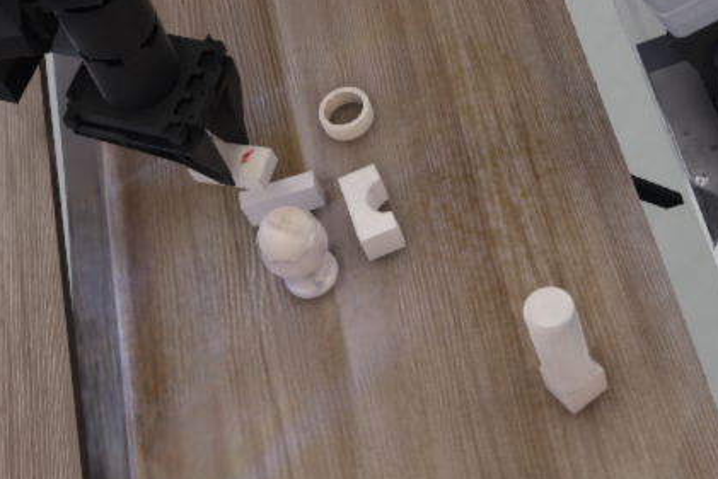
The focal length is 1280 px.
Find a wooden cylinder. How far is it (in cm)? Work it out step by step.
Pixel: (565, 341)
Opposite edges: (535, 347), (581, 331)
Size in pixels = sqrt((581 - 535)**2 + (347 - 331)**2) = 49 px
Real size ~ 2.9 cm
Depth = focal length * real size / size in pixels = 1280 * 2.9 / 49 = 75.8 cm
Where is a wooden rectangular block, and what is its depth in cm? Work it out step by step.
Pixel: (256, 164)
Opposite edges: (240, 187), (246, 145)
Size in pixels = sqrt((246 - 240)**2 + (187 - 145)**2) = 42 px
Real size ~ 3.1 cm
Depth = focal length * real size / size in pixels = 1280 * 3.1 / 42 = 94.5 cm
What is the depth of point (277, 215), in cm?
90.2
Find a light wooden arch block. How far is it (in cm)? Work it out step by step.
Pixel: (370, 196)
Opposite edges: (356, 170), (386, 253)
Size in pixels = sqrt((386 - 356)**2 + (253 - 170)**2) = 88 px
Real size ~ 6.8 cm
Depth = focal length * real size / size in pixels = 1280 * 6.8 / 88 = 98.9 cm
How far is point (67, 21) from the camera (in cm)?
77.9
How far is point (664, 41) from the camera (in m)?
0.953
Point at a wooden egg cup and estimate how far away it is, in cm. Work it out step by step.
Pixel: (314, 271)
Opposite edges: (278, 274), (327, 240)
Size in pixels = sqrt((327 - 278)**2 + (274 - 240)**2) = 60 px
Real size ~ 4.3 cm
Depth = focal length * real size / size in pixels = 1280 * 4.3 / 60 = 91.7 cm
